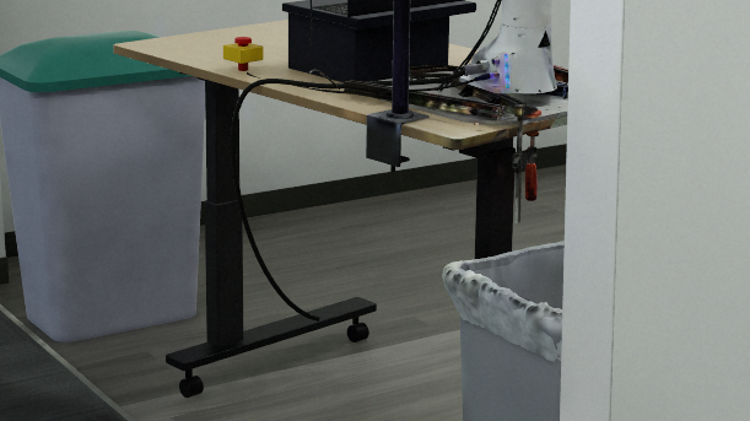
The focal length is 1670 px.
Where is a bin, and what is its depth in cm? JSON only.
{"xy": [128, 124], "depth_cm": 458.7}
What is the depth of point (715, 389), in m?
2.255
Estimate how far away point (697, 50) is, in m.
2.191
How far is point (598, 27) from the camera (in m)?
2.354
